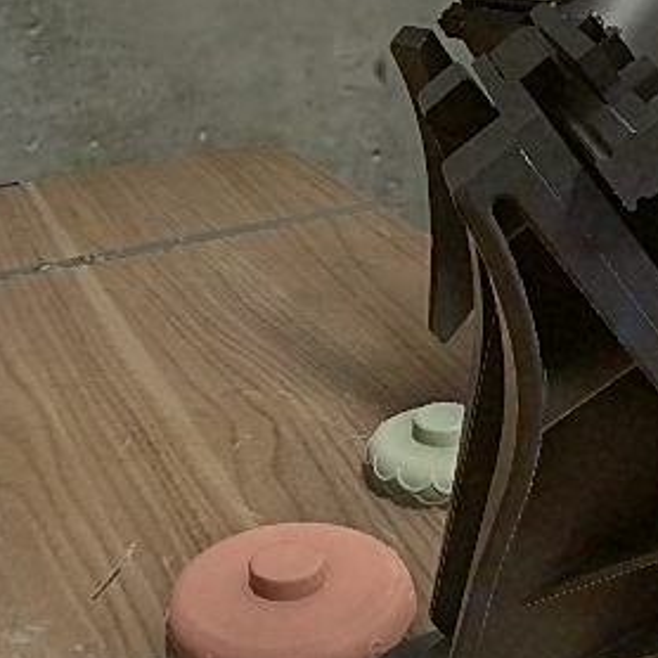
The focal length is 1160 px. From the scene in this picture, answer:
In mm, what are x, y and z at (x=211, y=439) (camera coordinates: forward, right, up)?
(529, -54, -51)

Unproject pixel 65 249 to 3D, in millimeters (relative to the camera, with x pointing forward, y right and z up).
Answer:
(802, -179, 52)

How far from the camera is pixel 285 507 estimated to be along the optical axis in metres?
0.47

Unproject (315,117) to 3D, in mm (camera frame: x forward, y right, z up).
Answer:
(1058, -11, 185)

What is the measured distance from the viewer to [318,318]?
0.66 meters

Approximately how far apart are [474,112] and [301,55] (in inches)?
33.20

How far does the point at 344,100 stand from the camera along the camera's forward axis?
106.3cm

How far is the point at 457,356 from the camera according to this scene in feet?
1.95

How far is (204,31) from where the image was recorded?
3.282 feet

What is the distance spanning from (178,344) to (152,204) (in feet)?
0.90

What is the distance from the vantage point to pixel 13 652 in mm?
392

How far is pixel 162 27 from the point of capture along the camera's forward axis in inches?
38.85

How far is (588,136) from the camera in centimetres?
17.0

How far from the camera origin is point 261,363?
1.981 ft
